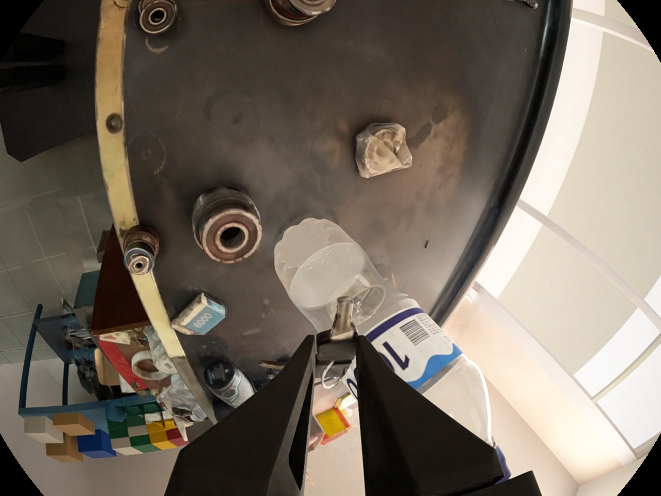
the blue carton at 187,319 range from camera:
23 centimeters
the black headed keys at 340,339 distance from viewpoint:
10 centimeters
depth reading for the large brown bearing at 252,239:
19 centimeters
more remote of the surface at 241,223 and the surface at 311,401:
the surface at 241,223
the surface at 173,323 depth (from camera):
23 centimeters
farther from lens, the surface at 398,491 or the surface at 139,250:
the surface at 139,250
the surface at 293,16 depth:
12 centimeters
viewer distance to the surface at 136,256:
15 centimeters
